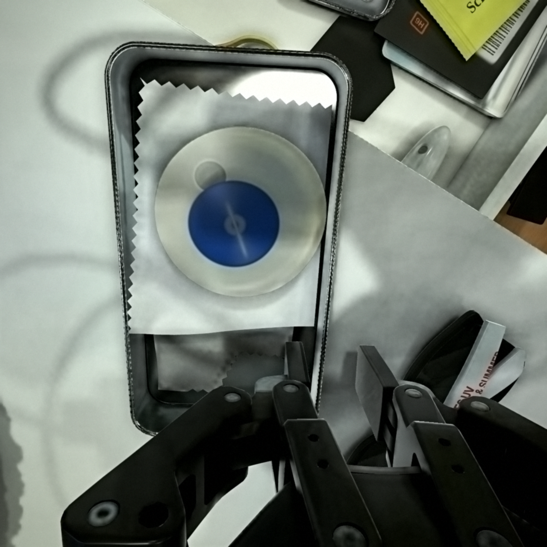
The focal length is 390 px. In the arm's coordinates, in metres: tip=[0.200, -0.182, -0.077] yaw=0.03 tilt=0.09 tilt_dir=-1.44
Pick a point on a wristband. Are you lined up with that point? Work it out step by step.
Wristband: pixel (248, 38)
Going straight down, the gripper lands at: (322, 346)
Error right in the image ≈ -0.045 m
Error up in the image ≈ 0.154 m
Image right, in the arm's axes = (cos(yaw), sin(yaw)) = (cos(0.03), sin(0.03)) = (1.000, 0.030)
Image up, in the arm's axes = (-sin(yaw), cos(yaw)) = (-0.030, 1.000)
Move = error right × image right + error up × image up = -0.045 × (1.000, 0.030) + 0.154 × (-0.030, 1.000) = (-0.050, 0.153) m
Goal = tip + move = (0.200, -0.182) + (-0.050, 0.153) = (0.150, -0.029) m
Distance to move = √((-0.050)² + 0.153²) = 0.161 m
Lined up (within 0.02 m)? 0.161 ≥ 0.02, so no
